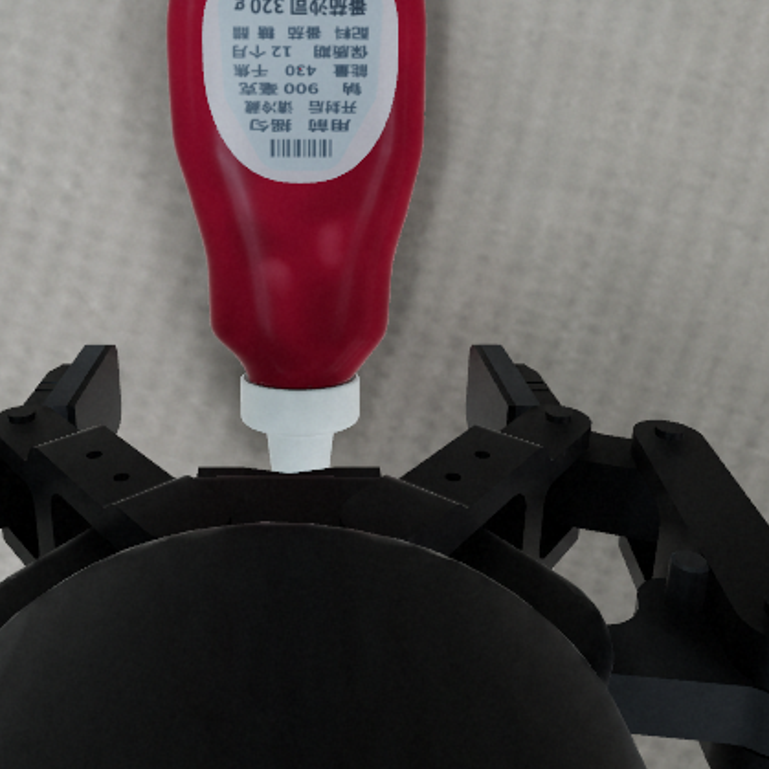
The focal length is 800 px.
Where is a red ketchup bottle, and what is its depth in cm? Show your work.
Pixel: (331, 142)
Edges: (174, 147), (421, 147)
Size in pixels = 421 - 174 = 247 px
True size: about 7.4 cm
Distance from the camera = focal length * true size / size in pixels = 800 * 7.4 / 247 = 24.0 cm
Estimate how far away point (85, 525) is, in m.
0.135
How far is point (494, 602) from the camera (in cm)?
7.1
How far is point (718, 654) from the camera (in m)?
0.103
